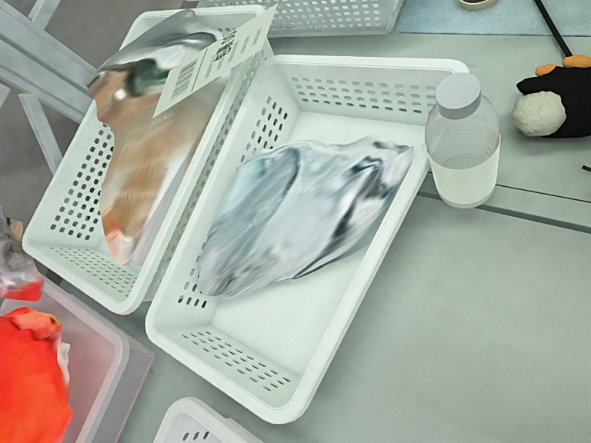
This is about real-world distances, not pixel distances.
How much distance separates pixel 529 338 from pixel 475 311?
5.3 centimetres

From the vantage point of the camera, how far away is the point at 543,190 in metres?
0.393

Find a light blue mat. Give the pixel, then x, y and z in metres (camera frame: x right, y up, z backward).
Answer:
(429,18), at (0.194, 0.296, -0.524)

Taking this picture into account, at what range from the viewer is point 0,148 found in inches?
40.14

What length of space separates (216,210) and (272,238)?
0.092 meters

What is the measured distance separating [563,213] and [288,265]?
0.998 ft

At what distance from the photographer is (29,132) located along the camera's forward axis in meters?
0.971

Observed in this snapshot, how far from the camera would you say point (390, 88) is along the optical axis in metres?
0.442

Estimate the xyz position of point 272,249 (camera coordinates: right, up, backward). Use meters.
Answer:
(-0.030, -0.036, -0.457)

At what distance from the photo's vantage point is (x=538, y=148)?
0.409 m

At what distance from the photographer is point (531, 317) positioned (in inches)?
14.31

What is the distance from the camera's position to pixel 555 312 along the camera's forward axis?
356mm

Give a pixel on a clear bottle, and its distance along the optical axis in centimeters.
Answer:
[462,146], 29.7 centimeters

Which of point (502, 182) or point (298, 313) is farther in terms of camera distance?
point (298, 313)

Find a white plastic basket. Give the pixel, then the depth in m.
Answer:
(340, 191), 0.430 m

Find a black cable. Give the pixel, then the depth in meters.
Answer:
(566, 52), 0.419 meters

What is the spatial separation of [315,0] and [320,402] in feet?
1.795

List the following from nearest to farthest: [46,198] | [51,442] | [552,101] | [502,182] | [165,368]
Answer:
[552,101]
[502,182]
[51,442]
[165,368]
[46,198]

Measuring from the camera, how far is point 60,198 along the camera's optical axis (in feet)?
2.067

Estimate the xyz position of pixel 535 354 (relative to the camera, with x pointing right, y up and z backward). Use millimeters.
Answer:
(235, -130, -353)

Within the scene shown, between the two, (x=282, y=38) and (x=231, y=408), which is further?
(x=282, y=38)
